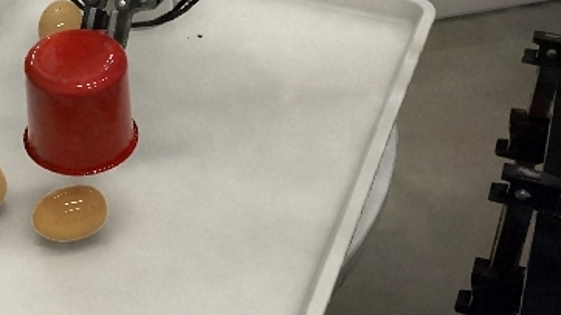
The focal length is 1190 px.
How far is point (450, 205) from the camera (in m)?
2.183
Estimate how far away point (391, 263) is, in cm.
205.2
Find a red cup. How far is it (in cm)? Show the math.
Position in the image: (96, 101)
Opposite edges: (80, 29), (80, 176)
Size in the image = 176 - 29 = 147 px
True size: about 11.4 cm
Distance from the camera = focal length * true size / size in the image = 1190 * 11.4 / 147 = 92.3 cm
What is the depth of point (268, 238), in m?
0.990
